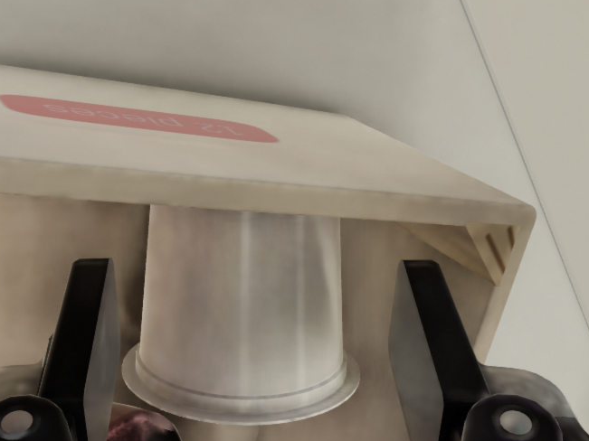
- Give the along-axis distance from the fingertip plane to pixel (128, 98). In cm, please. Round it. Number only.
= 2
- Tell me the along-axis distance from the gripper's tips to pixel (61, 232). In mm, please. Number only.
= 22
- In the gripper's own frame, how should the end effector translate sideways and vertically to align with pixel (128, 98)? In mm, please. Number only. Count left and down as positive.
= [23, -29]
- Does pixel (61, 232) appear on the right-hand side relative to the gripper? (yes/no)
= No.
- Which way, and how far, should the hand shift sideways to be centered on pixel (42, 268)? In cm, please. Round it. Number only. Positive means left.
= 4
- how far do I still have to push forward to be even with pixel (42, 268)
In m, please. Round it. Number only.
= 0.02
